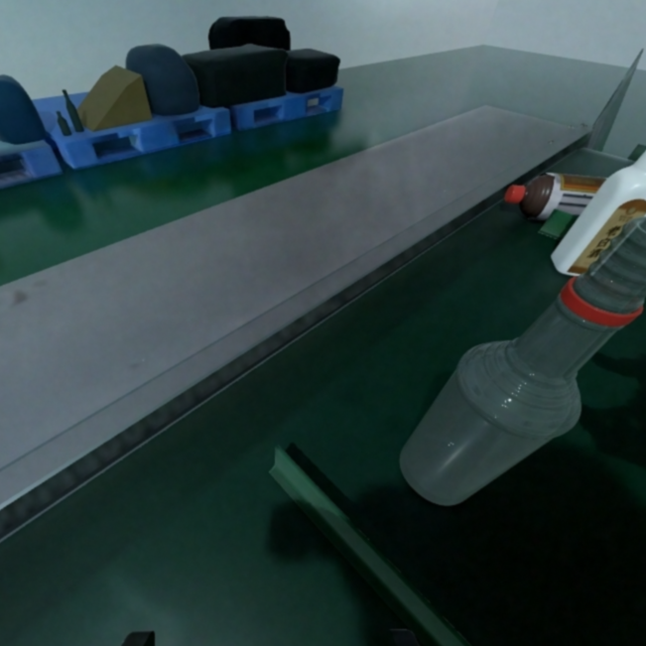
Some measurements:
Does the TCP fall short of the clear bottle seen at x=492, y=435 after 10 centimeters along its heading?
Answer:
Nope.
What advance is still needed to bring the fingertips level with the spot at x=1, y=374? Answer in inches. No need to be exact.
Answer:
9 inches.
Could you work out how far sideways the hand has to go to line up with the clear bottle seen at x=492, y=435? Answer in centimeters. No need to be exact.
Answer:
Right by 12 centimeters.
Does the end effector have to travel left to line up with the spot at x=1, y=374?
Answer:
Yep.
